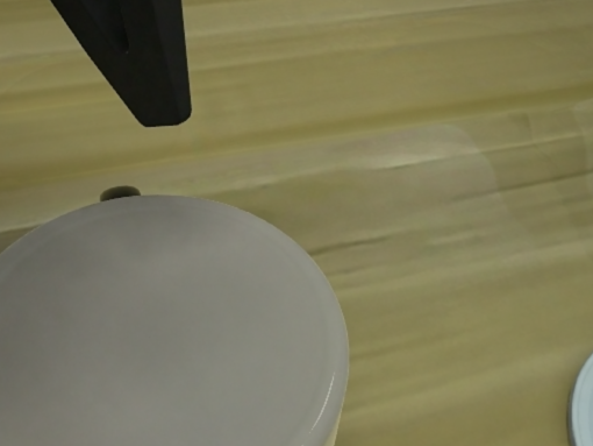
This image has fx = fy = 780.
Going by depth from the camera, is the spot at (x=180, y=43) the nearer one relative to the spot at (x=61, y=243)? Yes or no?
yes
Estimate how far from the lens the white mug @ (x=135, y=299) is. (in cm)
approx. 17.0 cm
Does the spot at (x=287, y=247) appear deeper in the image than the spot at (x=151, y=76)? Yes or no?
yes
